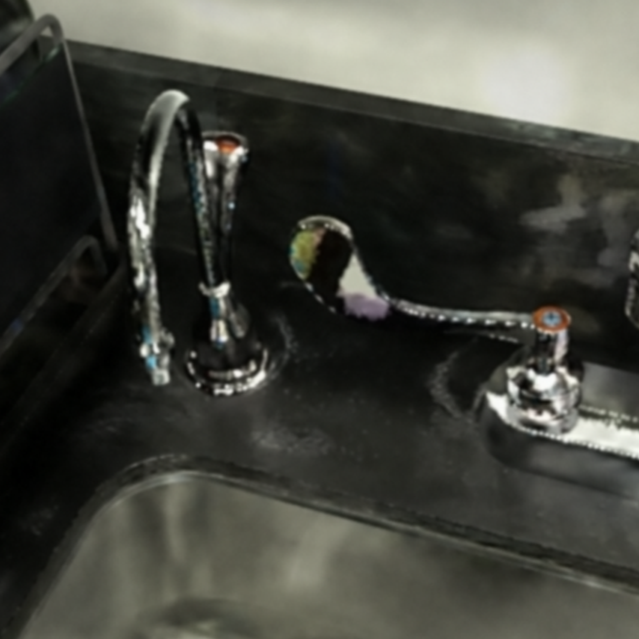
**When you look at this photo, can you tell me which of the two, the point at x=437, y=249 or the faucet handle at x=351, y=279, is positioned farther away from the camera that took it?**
The point at x=437, y=249

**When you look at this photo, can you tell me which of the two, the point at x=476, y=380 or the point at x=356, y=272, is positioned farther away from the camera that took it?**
The point at x=476, y=380

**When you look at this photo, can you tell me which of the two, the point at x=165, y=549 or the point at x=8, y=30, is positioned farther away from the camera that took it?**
The point at x=165, y=549

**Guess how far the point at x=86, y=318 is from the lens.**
0.549 metres

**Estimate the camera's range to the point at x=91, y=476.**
0.548 metres

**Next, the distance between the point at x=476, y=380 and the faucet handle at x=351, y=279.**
0.103 metres

